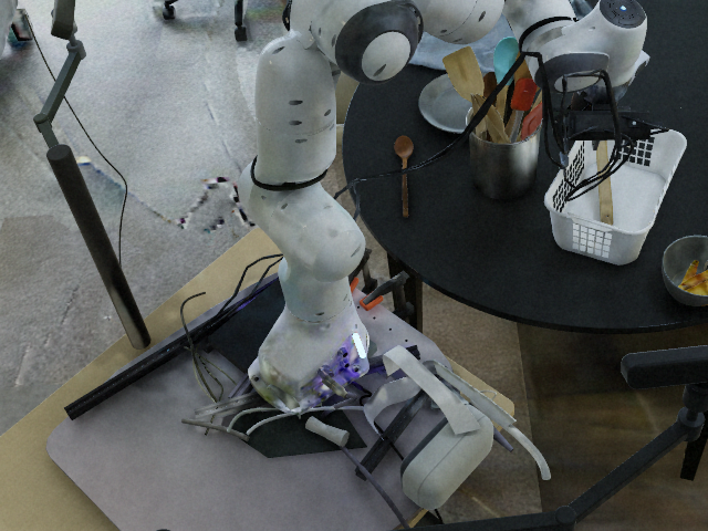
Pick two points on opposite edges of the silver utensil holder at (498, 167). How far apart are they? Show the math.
True size ≈ 13.0 cm
Edges: (470, 162), (537, 159)
Size in the image = √((537 - 470)² + (162 - 159)²) = 67 px
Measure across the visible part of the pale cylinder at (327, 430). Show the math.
True size ≈ 7.5 cm
Edges: (307, 420), (347, 440)
Size in the image = √((347 - 307)² + (440 - 420)²) = 45 px
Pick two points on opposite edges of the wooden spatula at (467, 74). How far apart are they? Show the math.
True size ≈ 6.0 cm
Edges: (451, 82), (479, 69)
Size in the image = √((479 - 451)² + (82 - 69)²) = 31 px
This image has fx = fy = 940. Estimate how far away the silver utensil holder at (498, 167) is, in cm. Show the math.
Distance = focal length · true size / size in the image = 940 · 13.0 / 67 = 182.4 cm
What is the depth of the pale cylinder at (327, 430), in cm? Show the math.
Distance = focal length · true size / size in the image = 940 · 7.5 / 45 = 156.7 cm
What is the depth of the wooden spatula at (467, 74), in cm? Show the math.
Distance = focal length · true size / size in the image = 940 · 6.0 / 31 = 181.9 cm
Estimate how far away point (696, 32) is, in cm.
212.4
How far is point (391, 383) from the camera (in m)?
1.57
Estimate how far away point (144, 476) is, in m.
1.58
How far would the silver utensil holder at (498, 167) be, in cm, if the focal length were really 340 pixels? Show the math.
Distance = focal length · true size / size in the image = 340 · 13.0 / 67 = 66.0 cm
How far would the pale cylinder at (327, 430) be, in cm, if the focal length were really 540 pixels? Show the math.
Distance = focal length · true size / size in the image = 540 · 7.5 / 45 = 90.0 cm
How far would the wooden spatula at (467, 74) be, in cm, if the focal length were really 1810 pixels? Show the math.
Distance = focal length · true size / size in the image = 1810 · 6.0 / 31 = 350.3 cm
